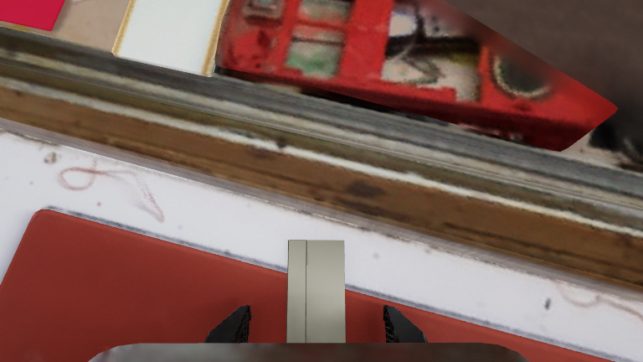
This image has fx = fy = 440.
Range to the point at (120, 338)? Give it in centimetres. Just the number. 14.6
What distance separates the pale grey rectangular plate at pixel (314, 260) from the camera? Give it in centimetres. Just the number. 15.2
How far is the point at (79, 323) from me, looking through this camera? Give it in centimetres. Just the number. 14.8
